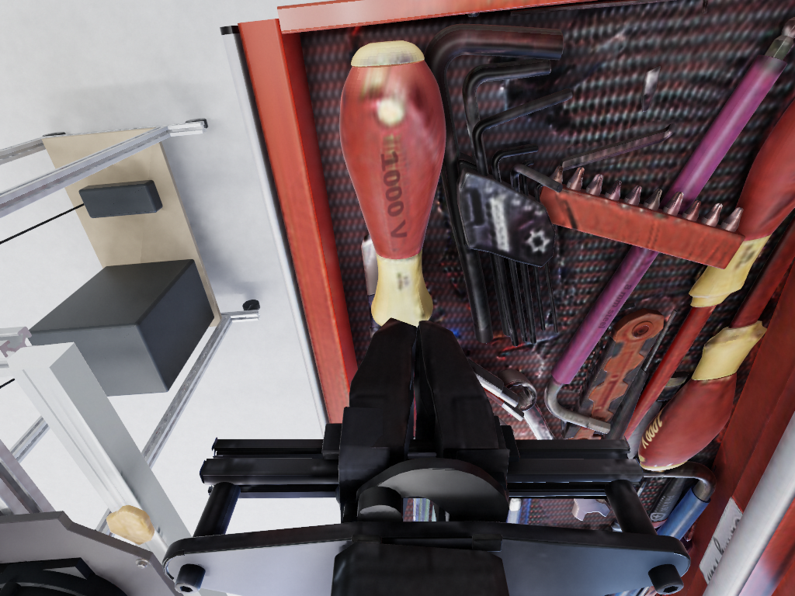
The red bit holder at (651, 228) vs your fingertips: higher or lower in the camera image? higher
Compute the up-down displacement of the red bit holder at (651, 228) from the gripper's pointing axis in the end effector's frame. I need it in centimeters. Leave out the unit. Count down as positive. -1.4
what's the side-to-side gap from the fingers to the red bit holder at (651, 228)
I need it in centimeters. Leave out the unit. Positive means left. -10.2
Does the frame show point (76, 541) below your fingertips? yes
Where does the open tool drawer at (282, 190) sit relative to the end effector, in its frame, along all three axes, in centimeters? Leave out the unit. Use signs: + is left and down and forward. +4.9, -3.4, +5.5
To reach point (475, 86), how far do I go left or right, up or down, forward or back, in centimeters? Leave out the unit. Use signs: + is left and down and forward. -2.4, -6.8, +7.6
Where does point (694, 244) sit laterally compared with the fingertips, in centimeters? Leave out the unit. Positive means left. -12.0
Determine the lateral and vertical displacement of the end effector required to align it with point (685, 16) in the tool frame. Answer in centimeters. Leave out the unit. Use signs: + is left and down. -10.1, -9.0
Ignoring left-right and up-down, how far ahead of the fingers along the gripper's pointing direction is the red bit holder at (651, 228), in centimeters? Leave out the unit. 6.7
